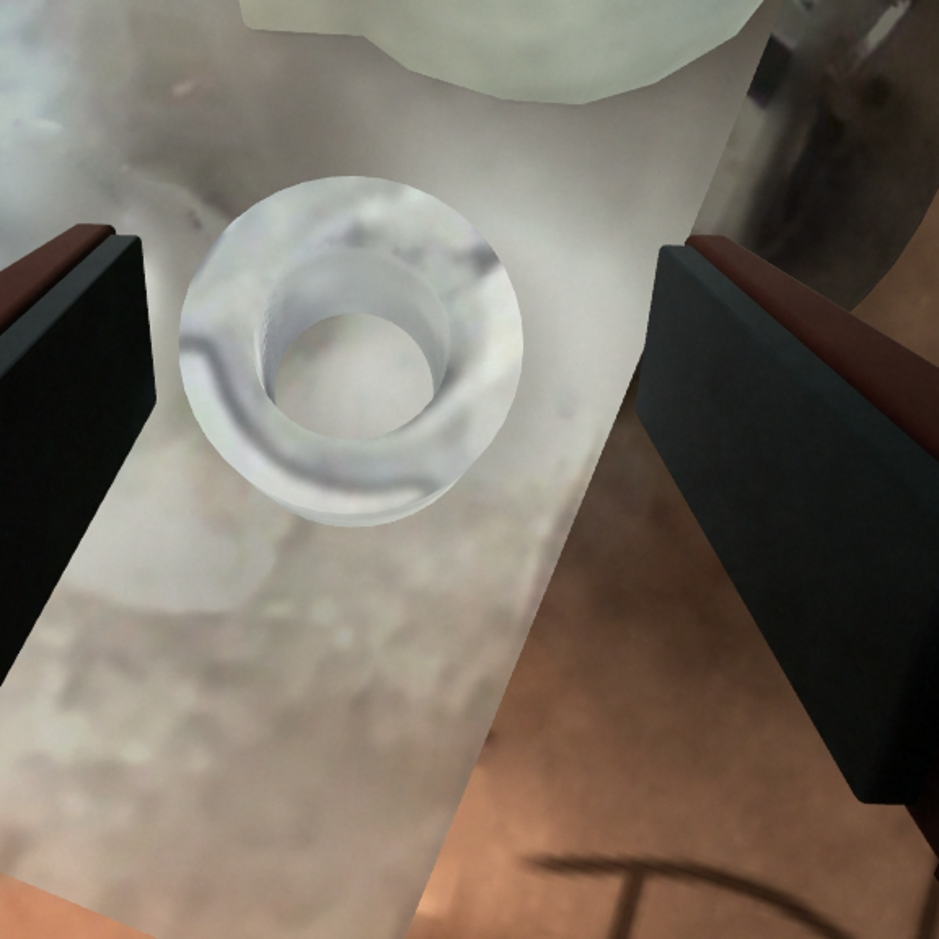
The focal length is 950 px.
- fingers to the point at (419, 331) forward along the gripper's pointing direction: 0.017 meters
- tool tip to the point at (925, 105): 0.418 meters
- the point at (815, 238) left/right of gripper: right
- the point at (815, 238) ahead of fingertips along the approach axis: 0.307 meters
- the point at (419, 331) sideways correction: right: 0.003 meters
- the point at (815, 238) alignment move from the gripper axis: right: 0.182 meters, down: 0.064 meters
